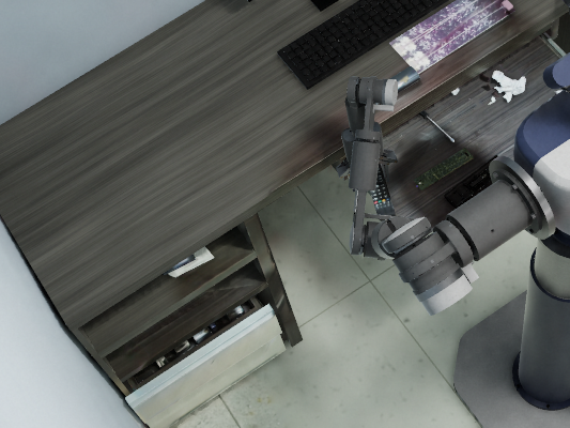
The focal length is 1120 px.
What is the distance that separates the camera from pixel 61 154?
2.80 m

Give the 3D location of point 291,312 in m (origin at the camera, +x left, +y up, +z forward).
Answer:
(-0.018, -0.285, 3.222)

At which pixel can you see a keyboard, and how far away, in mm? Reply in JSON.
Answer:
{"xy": [321, 50], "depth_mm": 2800}

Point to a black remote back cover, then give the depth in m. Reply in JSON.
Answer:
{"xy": [474, 178], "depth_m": 2.714}

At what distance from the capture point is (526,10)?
2.79 metres

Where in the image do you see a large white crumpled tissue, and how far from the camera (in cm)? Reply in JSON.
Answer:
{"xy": [506, 85], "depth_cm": 280.3}

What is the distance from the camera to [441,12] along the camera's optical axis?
2.83 m

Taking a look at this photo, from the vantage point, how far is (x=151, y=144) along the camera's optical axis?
2.77m

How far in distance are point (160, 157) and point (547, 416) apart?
1.33 metres

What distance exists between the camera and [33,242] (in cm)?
268.9

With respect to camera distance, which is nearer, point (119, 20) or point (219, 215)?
point (219, 215)

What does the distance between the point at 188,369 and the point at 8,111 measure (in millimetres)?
825

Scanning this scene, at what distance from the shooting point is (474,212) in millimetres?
2030

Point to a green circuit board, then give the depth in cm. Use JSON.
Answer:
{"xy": [447, 166], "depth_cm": 273.7}

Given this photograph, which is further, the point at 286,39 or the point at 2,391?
the point at 286,39

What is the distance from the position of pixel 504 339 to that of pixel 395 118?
911 mm

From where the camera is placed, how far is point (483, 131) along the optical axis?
9.111 feet

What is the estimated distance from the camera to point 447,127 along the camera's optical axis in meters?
2.80

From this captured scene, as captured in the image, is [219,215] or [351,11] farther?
[351,11]

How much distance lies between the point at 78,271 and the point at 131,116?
43.5 cm

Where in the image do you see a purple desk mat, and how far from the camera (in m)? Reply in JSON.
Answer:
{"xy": [429, 42], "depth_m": 2.788}

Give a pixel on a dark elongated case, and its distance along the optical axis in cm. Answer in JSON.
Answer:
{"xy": [402, 78], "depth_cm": 272.8}

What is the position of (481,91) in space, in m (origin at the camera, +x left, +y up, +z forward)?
(-0.498, 0.310, 2.831)
